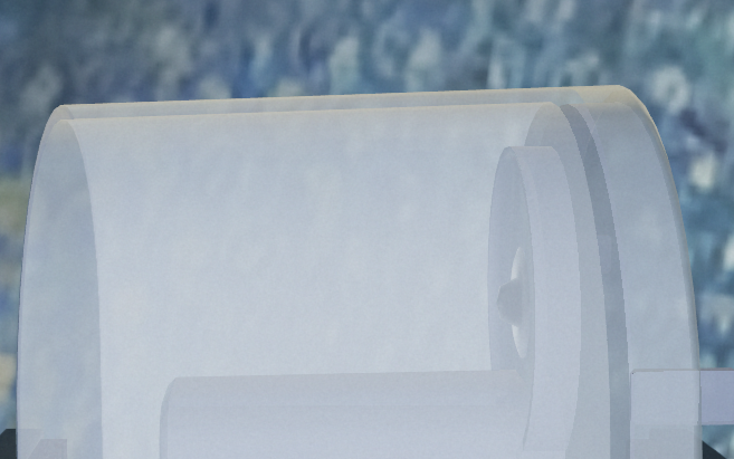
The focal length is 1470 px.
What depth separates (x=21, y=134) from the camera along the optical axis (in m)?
0.213

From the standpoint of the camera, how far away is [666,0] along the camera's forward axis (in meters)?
0.218

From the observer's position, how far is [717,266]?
0.223 metres

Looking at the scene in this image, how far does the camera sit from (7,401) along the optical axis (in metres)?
0.216

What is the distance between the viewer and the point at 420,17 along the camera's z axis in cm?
21.5

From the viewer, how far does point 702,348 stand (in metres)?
0.224

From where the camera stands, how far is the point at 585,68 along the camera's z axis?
218 mm

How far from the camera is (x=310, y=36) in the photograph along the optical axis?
0.702 feet
